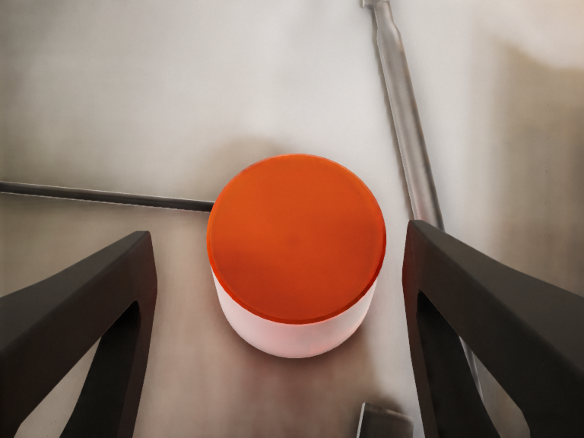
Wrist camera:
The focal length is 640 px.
The thin dark rod at pixel <128, 199> appears at a camera distance of 15.1 cm.
Measured in 3D, the distance from the thin dark rod at pixel <128, 199> to the orange cylinder at pixel <283, 279> is 5.5 cm.
Point <477, 281> and point <518, 320> are 1.3 cm apart.
The depth of point <136, 364> is 11.2 cm.
From the lens, the orange cylinder at pixel <283, 279> is about 11.3 cm away.
Seen from the camera, point <477, 281> lies at a depth of 8.0 cm.
